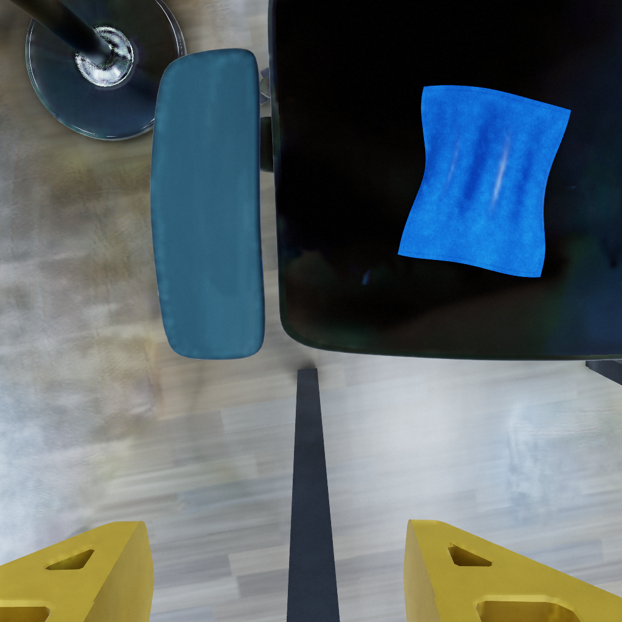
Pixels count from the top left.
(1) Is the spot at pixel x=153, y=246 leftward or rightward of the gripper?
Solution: Left.
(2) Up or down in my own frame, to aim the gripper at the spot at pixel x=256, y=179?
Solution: Down.
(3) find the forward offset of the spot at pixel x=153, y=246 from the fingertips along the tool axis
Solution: 0.402 metres.
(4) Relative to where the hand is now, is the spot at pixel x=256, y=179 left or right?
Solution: Left.
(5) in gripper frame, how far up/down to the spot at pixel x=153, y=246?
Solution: Down by 0.123 metres.
